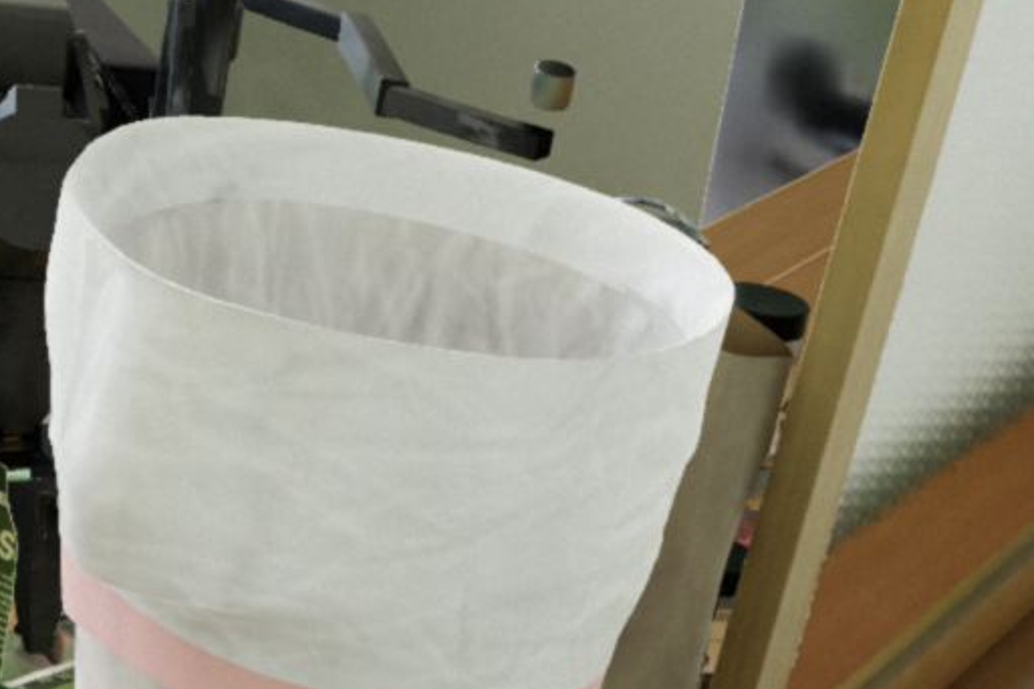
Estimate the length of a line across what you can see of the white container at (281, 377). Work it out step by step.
True size ≈ 21.9 cm
Edges: (50, 364), (667, 518)
Size in pixels = √((667 − 50)² + (518 − 364)²) = 636 px
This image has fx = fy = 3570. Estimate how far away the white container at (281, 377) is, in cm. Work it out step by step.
Depth = focal length × true size / size in pixels = 3570 × 21.9 / 636 = 122.9 cm
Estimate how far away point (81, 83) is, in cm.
150.8
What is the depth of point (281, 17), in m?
2.413
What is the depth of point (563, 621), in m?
1.228
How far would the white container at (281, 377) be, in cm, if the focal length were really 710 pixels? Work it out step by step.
Depth = focal length × true size / size in pixels = 710 × 21.9 / 636 = 24.4 cm
